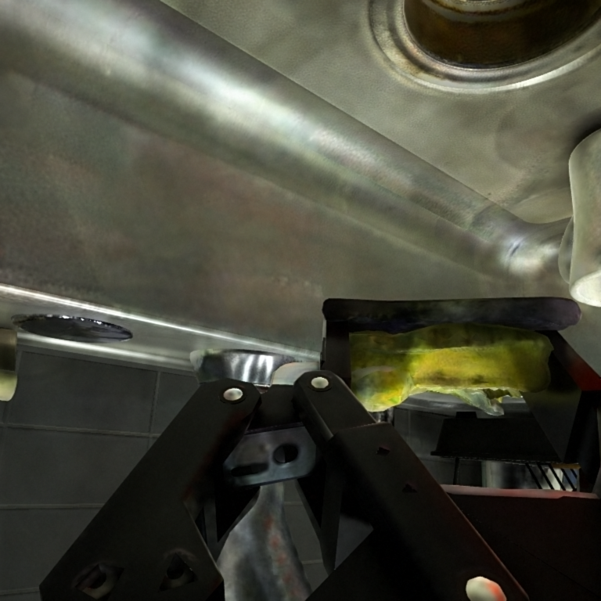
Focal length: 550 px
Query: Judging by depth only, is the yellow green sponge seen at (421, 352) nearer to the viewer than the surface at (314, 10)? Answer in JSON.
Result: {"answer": true}
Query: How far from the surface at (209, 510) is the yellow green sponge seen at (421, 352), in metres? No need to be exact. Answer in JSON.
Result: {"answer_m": 0.07}
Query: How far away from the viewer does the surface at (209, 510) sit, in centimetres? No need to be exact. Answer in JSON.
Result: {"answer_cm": 10}
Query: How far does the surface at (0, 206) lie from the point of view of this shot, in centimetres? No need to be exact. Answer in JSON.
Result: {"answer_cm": 21}
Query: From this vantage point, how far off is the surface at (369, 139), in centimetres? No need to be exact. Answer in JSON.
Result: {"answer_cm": 31}
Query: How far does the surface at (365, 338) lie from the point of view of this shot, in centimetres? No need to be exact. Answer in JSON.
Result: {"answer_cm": 15}
